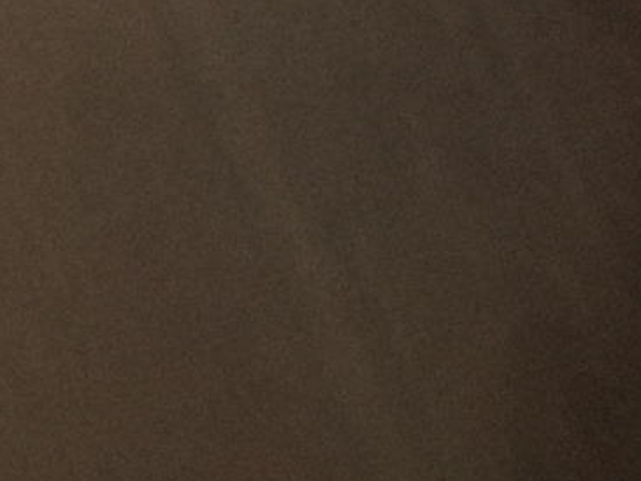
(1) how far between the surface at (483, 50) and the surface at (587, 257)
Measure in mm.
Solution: 34
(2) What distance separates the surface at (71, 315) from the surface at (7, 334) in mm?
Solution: 9
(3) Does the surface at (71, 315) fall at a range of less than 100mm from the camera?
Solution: no
